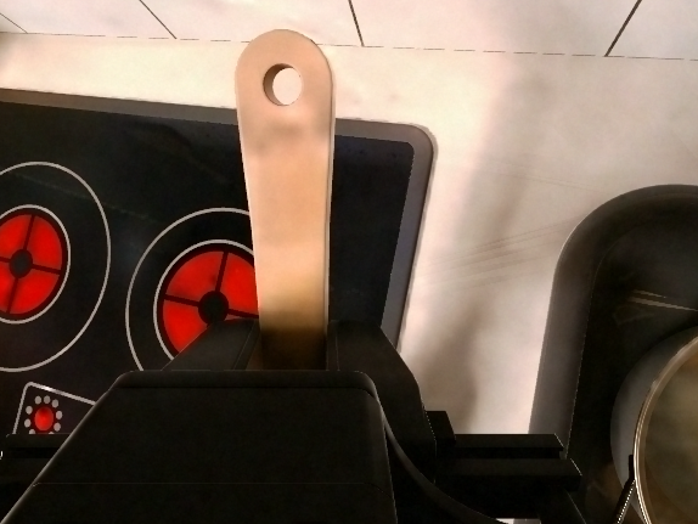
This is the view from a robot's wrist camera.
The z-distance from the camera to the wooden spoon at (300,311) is 10.1 cm.
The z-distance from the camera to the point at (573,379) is 16.0 cm.
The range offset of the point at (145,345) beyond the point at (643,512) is 3.9 cm.
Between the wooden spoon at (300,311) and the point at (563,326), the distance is 10.8 cm.
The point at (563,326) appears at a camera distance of 16.2 cm.
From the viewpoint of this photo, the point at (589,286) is 16.3 cm away.
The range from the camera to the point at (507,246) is 17.4 cm.
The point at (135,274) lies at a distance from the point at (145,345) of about 3.4 cm.
